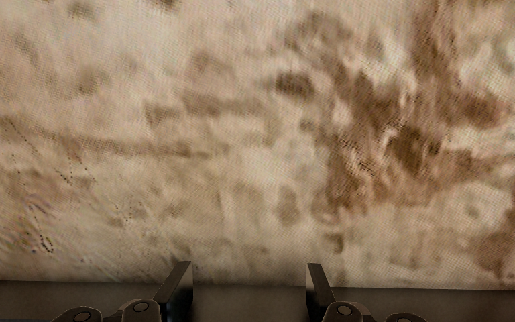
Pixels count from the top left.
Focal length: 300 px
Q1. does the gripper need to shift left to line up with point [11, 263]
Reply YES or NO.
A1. YES

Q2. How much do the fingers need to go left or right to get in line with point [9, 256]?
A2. Around 5.3 inches left.

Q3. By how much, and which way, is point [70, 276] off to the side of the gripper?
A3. 4.0 inches left, roughly.

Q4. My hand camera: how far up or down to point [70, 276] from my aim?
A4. Go 0.3 inches down.

